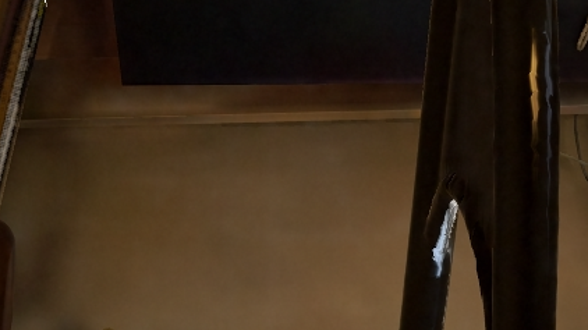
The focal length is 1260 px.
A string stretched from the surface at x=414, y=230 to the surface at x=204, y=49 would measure 4 feet.
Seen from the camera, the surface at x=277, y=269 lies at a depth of 6 feet.
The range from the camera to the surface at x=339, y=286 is 6 feet.
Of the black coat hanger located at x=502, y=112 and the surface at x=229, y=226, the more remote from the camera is the surface at x=229, y=226.
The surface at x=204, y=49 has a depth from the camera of 5 feet.
